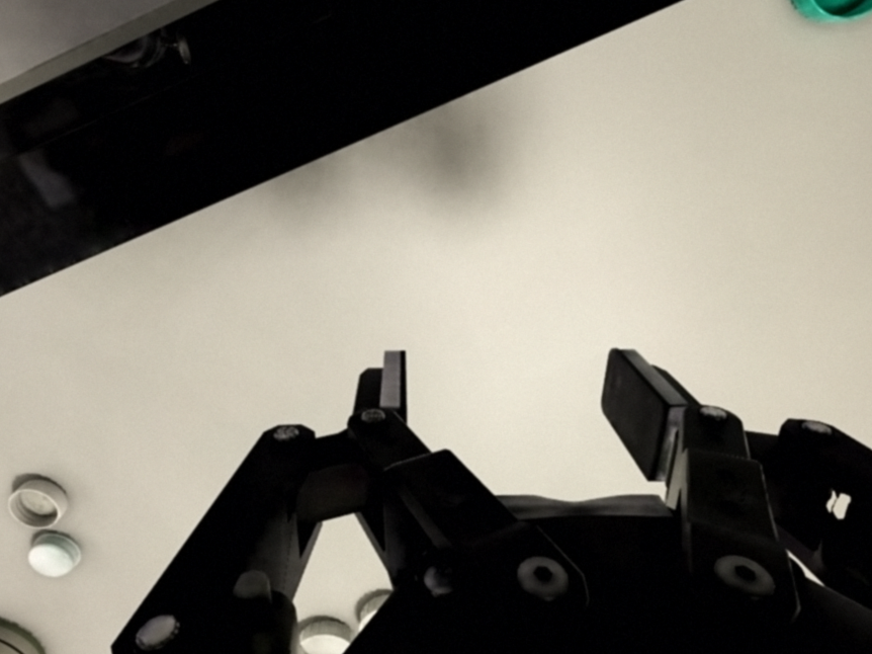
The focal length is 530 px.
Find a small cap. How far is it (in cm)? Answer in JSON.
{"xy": [45, 554], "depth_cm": 31.7}
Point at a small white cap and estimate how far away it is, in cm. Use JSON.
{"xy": [30, 505], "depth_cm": 31.3}
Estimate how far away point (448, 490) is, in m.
0.09
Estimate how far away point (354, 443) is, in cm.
11.4
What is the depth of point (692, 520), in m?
0.08
